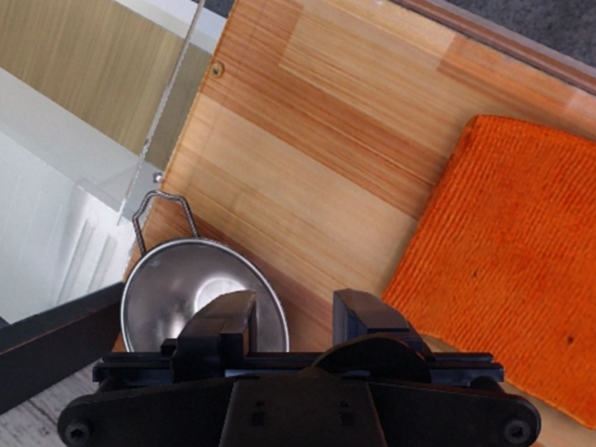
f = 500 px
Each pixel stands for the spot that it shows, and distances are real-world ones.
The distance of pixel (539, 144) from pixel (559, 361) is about 9.1 centimeters.
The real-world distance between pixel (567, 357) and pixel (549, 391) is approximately 1.7 centimeters.
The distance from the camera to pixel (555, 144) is 19.3 centimeters.
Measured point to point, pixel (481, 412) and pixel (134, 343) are 20.8 centimeters apart.
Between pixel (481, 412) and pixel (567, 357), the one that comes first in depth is pixel (481, 412).
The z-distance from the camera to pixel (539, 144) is 19.5 centimeters.
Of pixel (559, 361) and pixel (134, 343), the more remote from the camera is pixel (134, 343).
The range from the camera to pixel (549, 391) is 21.2 centimeters.
